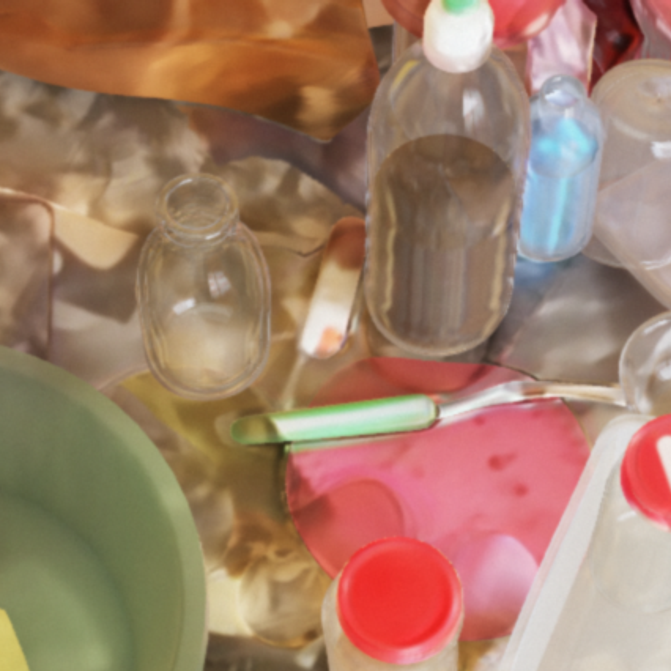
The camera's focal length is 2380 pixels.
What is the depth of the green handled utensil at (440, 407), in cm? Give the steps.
Real size ~ 20.5 cm
Endpoints: (230, 432), (614, 388)
Apparent size = sqrt((614 - 230)**2 + (432 - 388)**2) = 387 px
Depth = focal length * real size / apparent size = 2380 * 20.5 / 387 = 126.1 cm
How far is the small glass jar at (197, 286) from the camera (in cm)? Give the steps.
Real size ~ 6.9 cm
Endpoints: (135, 286), (270, 286)
Apparent size = 270 - 135 = 135 px
Depth = focal length * real size / apparent size = 2380 * 6.9 / 135 = 121.6 cm
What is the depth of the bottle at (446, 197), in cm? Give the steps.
Real size ~ 7.7 cm
Endpoints: (367, 192), (522, 202)
Apparent size = sqrt((522 - 367)**2 + (202 - 192)**2) = 155 px
Depth = focal length * real size / apparent size = 2380 * 7.7 / 155 = 118.2 cm
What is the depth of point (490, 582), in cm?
121.1
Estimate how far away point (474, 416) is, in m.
1.258
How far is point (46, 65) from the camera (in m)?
1.338
